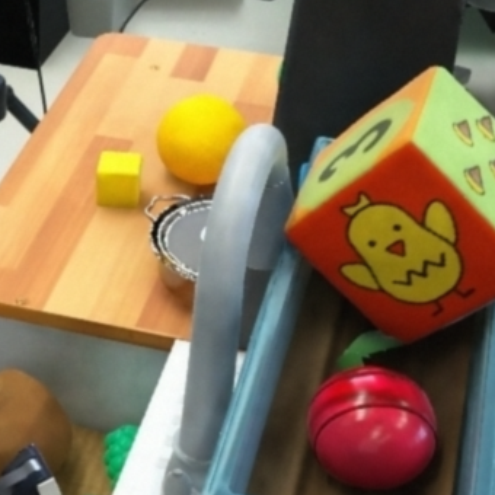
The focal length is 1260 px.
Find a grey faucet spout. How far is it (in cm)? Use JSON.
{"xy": [246, 198], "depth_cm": 52.1}
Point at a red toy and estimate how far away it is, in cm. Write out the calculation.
Position in the image: (389, 409)
Edges: (343, 355), (395, 487)
Apparent span = sqrt((395 - 343)^2 + (487 - 355)^2) = 142 px
Physical span: about 6.0 cm
Depth = focal length * physical span / apparent span = 1260 * 6.0 / 142 = 53.2 cm
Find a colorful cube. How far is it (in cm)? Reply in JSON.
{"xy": [436, 238], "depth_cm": 52.3}
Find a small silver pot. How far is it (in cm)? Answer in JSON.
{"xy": [171, 280], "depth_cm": 79.9}
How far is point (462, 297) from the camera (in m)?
0.536
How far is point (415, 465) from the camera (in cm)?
49.4
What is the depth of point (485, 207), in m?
0.513
